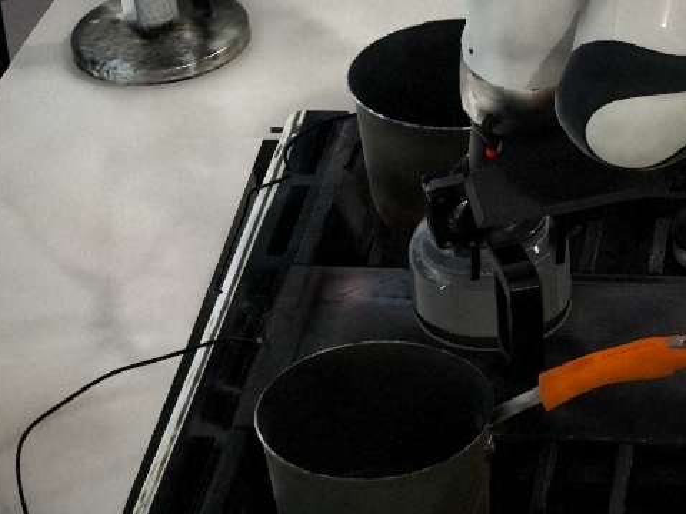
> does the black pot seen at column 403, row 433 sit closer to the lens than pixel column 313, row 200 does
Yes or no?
Yes
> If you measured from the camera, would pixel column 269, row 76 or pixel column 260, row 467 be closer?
pixel column 260, row 467
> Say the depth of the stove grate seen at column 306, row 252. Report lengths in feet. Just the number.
7.6
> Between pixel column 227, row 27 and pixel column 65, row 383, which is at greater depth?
pixel column 227, row 27
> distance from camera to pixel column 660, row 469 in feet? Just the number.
6.8
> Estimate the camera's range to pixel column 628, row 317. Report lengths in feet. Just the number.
7.3
